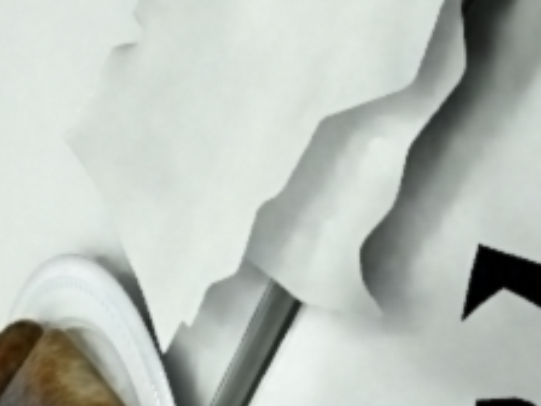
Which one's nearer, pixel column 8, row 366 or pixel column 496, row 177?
pixel column 496, row 177
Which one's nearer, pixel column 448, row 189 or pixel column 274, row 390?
pixel column 448, row 189
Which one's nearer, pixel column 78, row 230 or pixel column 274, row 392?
pixel column 274, row 392
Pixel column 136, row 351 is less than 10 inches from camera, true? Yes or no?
yes
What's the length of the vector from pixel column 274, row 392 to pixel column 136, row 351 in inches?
2 inches
